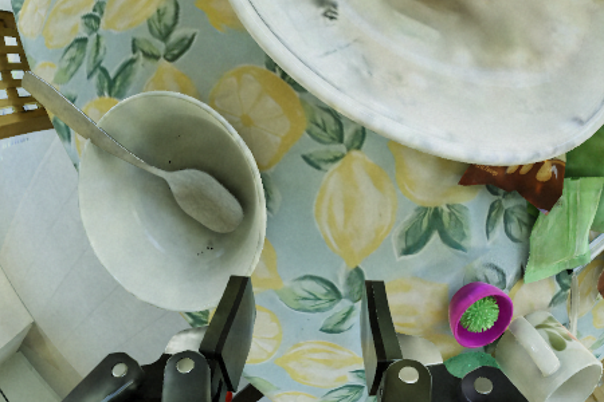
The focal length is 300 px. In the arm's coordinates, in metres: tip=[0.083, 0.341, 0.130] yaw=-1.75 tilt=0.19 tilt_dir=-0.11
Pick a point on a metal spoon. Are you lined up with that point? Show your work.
Metal spoon: at (196, 192)
Spot straight below the gripper: (319, 210)
Offset right in the picture: about -0.093 m
Offset up in the picture: about 0.018 m
Picture right, in the arm's axes = (cos(yaw), sin(yaw)) = (cos(-1.75), sin(-1.75)) = (-0.178, -0.984)
Picture up, in the arm's axes = (-sin(yaw), cos(yaw)) = (0.984, -0.178)
Move = offset right * picture right + offset up * picture up = -0.093 * (-0.178, -0.984) + 0.018 * (0.984, -0.178) = (0.034, 0.088) m
New position = tip + move = (0.083, 0.341) + (0.034, 0.088) = (0.117, 0.429) m
Length of the move = sqrt(0.034^2 + 0.088^2) = 0.094 m
Lined up (within 0.02 m)? 0.094 >= 0.02, so no
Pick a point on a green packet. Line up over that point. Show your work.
Green packet: at (553, 252)
Spot straight below the gripper: (319, 210)
Offset right in the picture: about 0.215 m
Offset up in the picture: about -0.037 m
Picture right, in the arm's axes = (cos(yaw), sin(yaw)) = (cos(-1.75), sin(-1.75)) = (-0.178, -0.984)
Picture up, in the arm's axes = (-sin(yaw), cos(yaw)) = (0.984, -0.178)
Move = offset right * picture right + offset up * picture up = 0.215 * (-0.178, -0.984) + (-0.037) * (0.984, -0.178) = (-0.075, -0.205) m
New position = tip + move = (0.083, 0.341) + (-0.075, -0.205) = (0.008, 0.136) m
Length of the move = sqrt((-0.075)^2 + (-0.205)^2) = 0.218 m
Lined up before the move (within 0.02 m)? 0.218 >= 0.02, so no
